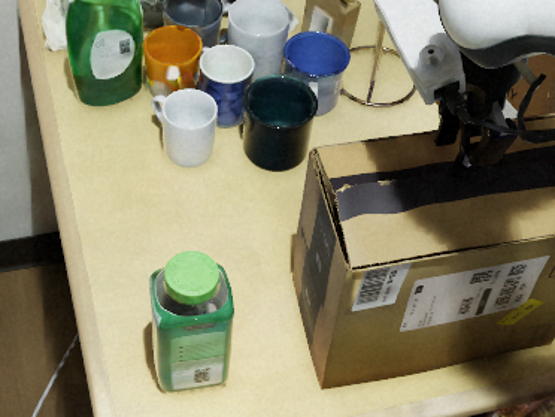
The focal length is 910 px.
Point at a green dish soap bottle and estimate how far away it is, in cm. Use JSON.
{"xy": [108, 65], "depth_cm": 129.1}
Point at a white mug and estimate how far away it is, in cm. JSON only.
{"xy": [191, 129], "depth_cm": 122.1}
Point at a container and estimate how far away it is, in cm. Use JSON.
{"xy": [199, 356], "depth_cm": 101.6}
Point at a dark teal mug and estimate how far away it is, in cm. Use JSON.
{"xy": [284, 102], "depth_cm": 130.3}
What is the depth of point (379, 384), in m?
1.103
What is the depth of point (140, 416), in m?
1.066
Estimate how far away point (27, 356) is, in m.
1.991
